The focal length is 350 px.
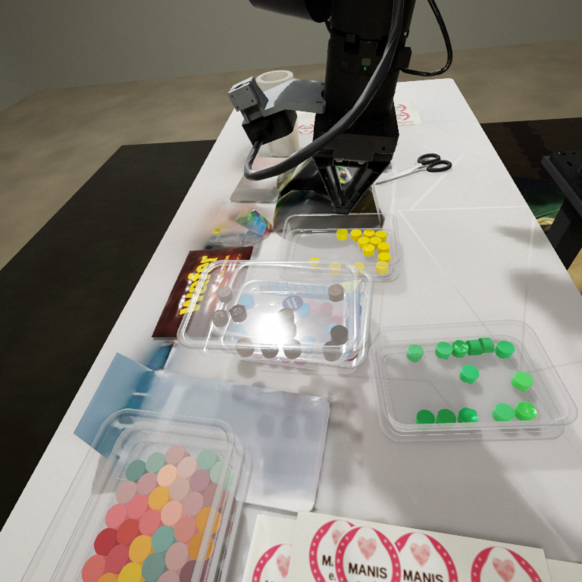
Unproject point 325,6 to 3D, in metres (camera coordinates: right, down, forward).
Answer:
(0.025, -0.210, 0.257)

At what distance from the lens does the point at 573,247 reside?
62.5 centimetres

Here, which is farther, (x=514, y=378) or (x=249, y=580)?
(x=514, y=378)

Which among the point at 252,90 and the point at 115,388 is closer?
the point at 252,90

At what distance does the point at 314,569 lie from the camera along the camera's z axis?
285 mm

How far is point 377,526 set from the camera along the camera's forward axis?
30.0 centimetres

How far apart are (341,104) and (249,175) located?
116 mm

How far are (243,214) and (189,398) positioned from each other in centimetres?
30.6

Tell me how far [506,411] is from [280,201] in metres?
0.412

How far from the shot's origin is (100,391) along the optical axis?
381mm

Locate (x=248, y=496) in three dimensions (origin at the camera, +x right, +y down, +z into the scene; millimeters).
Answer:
(-40, 192, 327)

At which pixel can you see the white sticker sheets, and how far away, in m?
[273,531], 0.309 m

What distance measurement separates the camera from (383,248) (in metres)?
0.520

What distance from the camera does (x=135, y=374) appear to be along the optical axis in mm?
416

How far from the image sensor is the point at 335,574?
0.923ft

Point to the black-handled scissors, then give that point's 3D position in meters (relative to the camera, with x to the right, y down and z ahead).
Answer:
[405, 173], at (0.220, -0.224, 0.670)

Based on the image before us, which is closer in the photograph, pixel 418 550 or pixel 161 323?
pixel 418 550

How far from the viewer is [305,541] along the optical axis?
0.979ft

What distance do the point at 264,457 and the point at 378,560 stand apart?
0.129m
